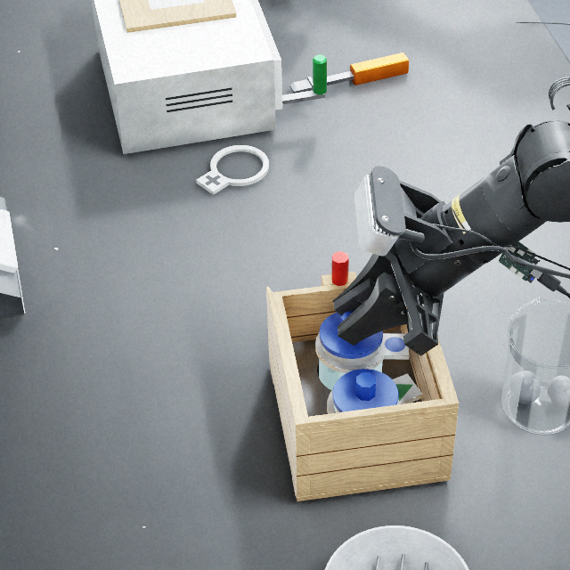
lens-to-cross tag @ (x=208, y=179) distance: 144 cm
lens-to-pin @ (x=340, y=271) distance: 119 cm
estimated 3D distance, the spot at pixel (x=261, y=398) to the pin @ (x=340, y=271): 14 cm
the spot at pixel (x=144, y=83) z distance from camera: 141 cm
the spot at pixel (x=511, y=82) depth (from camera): 155 cm
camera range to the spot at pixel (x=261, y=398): 124 cm
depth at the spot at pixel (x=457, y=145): 148 cm
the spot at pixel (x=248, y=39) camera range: 146 cm
